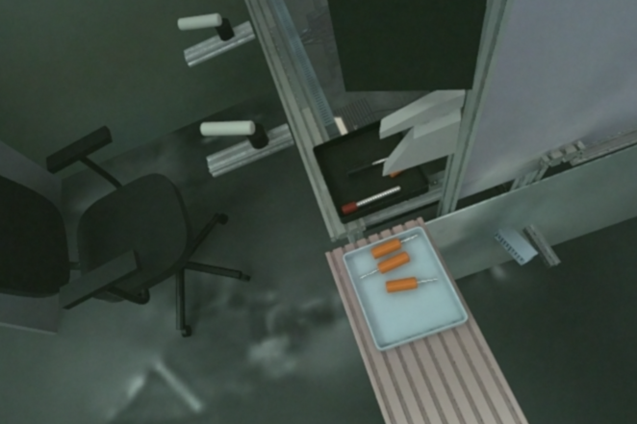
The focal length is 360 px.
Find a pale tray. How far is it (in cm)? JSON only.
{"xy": [393, 318], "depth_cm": 75.5}
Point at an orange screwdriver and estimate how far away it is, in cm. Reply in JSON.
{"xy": [393, 287], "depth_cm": 75.6}
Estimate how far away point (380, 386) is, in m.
0.724
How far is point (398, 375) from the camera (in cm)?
71.6
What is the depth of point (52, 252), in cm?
125.4
